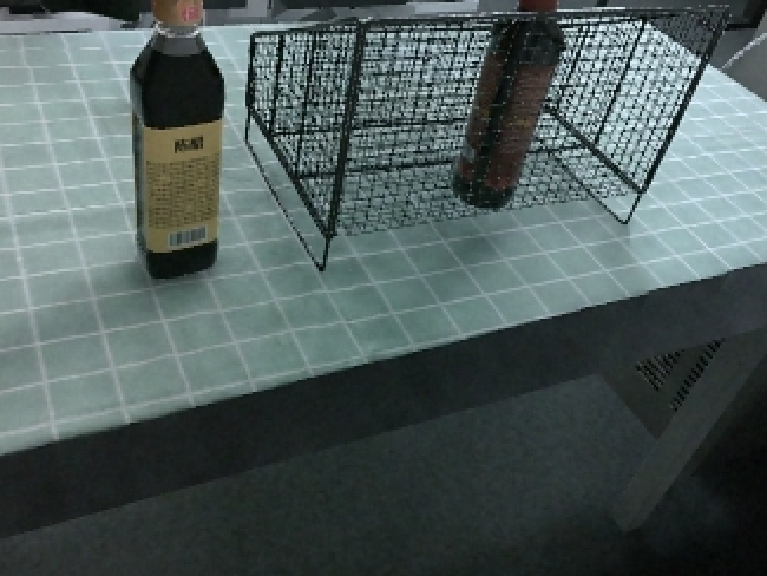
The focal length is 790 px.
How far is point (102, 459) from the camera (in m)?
0.567
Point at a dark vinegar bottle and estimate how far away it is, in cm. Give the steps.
Pixel: (164, 107)
Edges: (132, 127), (223, 127)
Apparent size = 223 − 132 = 91 px
Actual size ≈ 6.7 cm
Depth = focal length × actual size / apparent size = 790 × 6.7 / 91 = 58.2 cm
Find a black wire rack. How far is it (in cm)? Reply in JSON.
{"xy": [345, 116], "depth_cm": 59.4}
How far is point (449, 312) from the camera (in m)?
0.694
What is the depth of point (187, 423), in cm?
58.3
